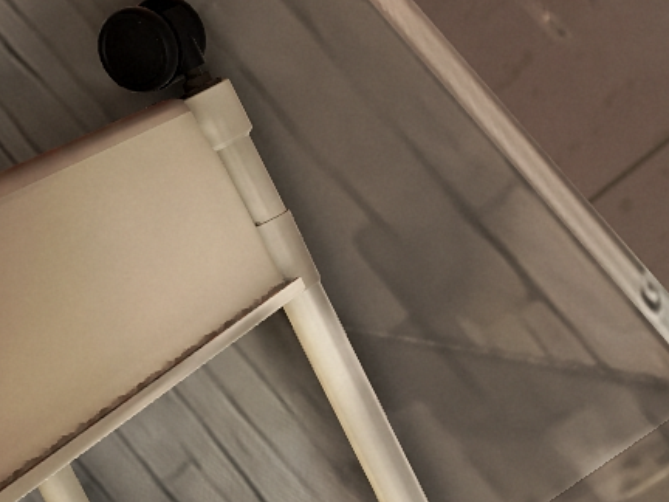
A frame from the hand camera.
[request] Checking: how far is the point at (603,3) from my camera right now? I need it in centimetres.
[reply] ~91.3 cm
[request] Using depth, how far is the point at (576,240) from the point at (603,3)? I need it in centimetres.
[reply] ~49.4 cm
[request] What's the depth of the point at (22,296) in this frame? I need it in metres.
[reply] ~0.393 m
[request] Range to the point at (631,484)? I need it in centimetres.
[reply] ~47.7 cm
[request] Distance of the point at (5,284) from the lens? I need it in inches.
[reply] ~15.3 in
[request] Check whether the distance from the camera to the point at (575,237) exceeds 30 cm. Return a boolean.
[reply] True
